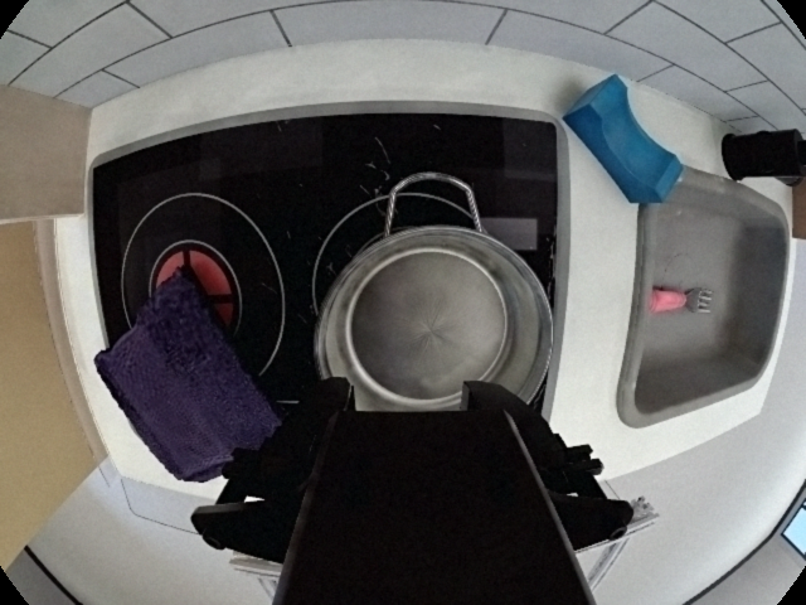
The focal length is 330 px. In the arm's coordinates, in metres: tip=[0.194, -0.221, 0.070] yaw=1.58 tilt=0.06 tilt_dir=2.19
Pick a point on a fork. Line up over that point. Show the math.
Fork: at (671, 303)
Where the gripper would land: (404, 354)
Offset right in the image ≈ 0.233 m
Offset up in the image ≈ 0.009 m
Image right, in the arm's axes = (cos(yaw), sin(yaw)) = (cos(1.58), sin(1.58)) = (-0.009, 1.000)
Image up, in the arm's axes = (-sin(yaw), cos(yaw)) = (-1.000, -0.009)
Move = offset right × image right + offset up × image up = 0.233 × (-0.009, 1.000) + 0.009 × (-1.000, -0.009) = (-0.011, 0.233) m
Goal = tip + move = (0.194, -0.221) + (-0.011, 0.233) = (0.183, 0.012) m
Length of the move = √((-0.011)² + 0.233²) = 0.233 m
Already lined up (within 0.02 m)? 0.233 ≥ 0.02, so no
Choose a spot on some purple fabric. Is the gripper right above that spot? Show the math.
Purple fabric: at (181, 383)
Where the gripper would land: (404, 354)
Offset right in the image ≈ -0.118 m
Offset up in the image ≈ -0.014 m
Image right, in the arm's axes = (cos(yaw), sin(yaw)) = (cos(1.58), sin(1.58)) = (-0.009, 1.000)
Image up, in the arm's axes = (-sin(yaw), cos(yaw)) = (-1.000, -0.009)
Move = offset right × image right + offset up × image up = -0.118 × (-0.009, 1.000) + (-0.014) × (-1.000, -0.009) = (0.015, -0.118) m
Goal = tip + move = (0.194, -0.221) + (0.015, -0.118) = (0.209, -0.339) m
Length of the move = √(0.015² + (-0.118)²) = 0.119 m
Lined up (within 0.02 m)? 0.119 ≥ 0.02, so no
